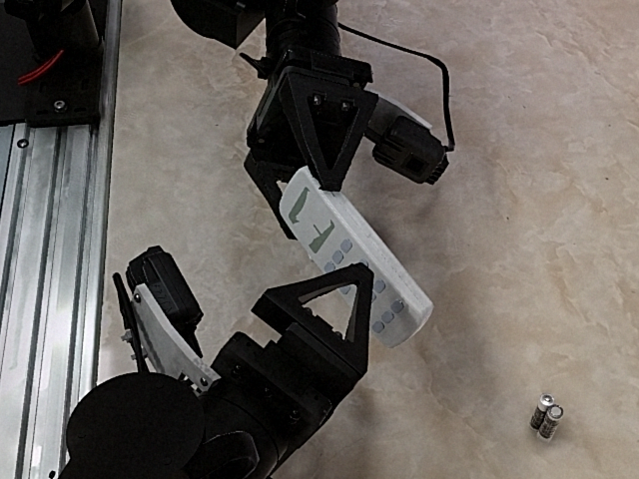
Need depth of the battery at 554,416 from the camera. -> The distance between the lens and the battery at 554,416 is 0.560 metres.
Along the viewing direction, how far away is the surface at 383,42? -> From where the picture was taken, the surface at 383,42 is about 0.670 metres away.
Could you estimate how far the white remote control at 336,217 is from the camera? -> The distance between the lens and the white remote control at 336,217 is 0.533 metres.
